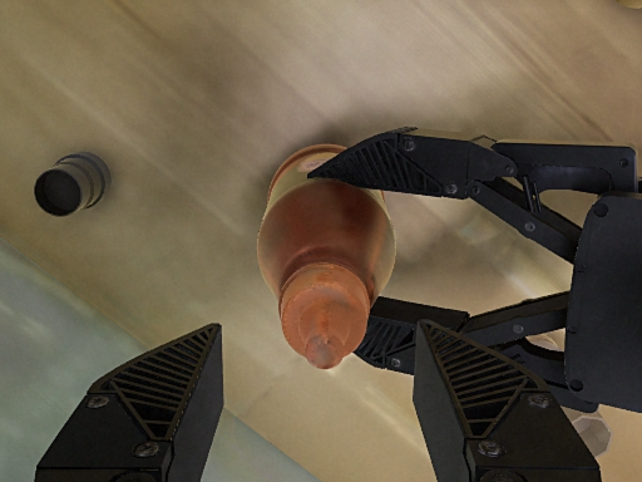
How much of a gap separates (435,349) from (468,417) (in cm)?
2.9

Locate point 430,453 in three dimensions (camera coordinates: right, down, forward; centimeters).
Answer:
(2.8, 5.5, 17.3)

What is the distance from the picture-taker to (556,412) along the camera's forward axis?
0.480 feet

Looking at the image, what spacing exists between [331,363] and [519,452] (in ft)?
0.251

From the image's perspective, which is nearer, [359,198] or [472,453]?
[472,453]

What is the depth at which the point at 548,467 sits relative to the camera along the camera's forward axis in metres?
0.127

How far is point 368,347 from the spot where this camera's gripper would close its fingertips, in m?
0.108

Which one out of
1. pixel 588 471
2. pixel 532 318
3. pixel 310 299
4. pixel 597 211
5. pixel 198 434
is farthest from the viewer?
pixel 532 318

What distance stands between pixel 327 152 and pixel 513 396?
0.783 ft

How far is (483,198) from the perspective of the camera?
0.269m

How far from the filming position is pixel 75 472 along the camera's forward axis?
125 mm

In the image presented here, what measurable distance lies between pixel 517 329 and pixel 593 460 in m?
0.149

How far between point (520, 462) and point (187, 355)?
8.8 centimetres

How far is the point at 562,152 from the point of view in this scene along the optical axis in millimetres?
257

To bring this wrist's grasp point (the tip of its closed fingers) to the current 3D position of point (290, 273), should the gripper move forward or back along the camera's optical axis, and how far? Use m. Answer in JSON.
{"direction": "forward", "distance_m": 0.038}

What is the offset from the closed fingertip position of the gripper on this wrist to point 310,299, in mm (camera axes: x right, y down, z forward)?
(-3, -16, 15)

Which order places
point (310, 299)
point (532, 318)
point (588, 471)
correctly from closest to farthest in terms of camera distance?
1. point (588, 471)
2. point (310, 299)
3. point (532, 318)

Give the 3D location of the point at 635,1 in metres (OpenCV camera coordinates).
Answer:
(0.168, -0.128, 0.357)

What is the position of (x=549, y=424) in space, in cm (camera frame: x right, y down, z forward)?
(4.8, 3.9, 14.1)

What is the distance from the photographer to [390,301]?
0.322m

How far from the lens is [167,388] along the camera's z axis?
159mm

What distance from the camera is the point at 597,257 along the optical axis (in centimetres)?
24.1

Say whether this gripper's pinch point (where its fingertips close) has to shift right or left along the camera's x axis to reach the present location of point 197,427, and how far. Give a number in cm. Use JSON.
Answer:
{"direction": "left", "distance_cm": 2.9}

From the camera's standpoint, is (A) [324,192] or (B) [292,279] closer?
(B) [292,279]

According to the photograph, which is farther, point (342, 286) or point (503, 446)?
point (342, 286)

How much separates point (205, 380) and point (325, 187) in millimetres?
133

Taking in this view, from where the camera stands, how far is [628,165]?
0.247 meters
